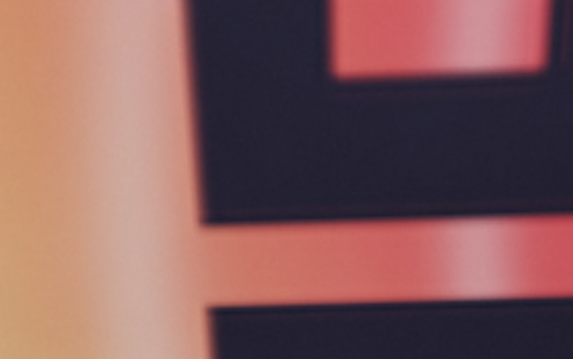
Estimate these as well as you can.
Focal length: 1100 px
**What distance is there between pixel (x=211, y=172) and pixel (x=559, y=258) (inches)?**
0.5 in

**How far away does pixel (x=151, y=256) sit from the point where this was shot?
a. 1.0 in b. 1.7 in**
b.

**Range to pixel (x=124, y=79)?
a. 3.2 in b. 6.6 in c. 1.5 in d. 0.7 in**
c.

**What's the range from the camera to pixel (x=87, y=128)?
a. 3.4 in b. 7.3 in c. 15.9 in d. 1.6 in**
d.

